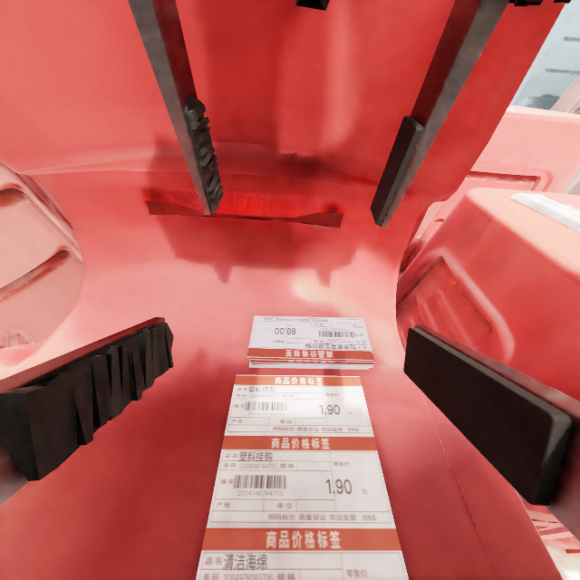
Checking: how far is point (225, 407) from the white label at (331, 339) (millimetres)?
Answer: Around 90 millimetres
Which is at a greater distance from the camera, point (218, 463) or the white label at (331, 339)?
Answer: The white label at (331, 339)
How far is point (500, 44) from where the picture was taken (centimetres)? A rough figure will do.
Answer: Around 11 centimetres
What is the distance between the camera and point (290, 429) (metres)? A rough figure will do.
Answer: Around 0.13 metres
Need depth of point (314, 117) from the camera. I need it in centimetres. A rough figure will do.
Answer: Around 17 centimetres
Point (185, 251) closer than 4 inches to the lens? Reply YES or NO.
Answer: NO
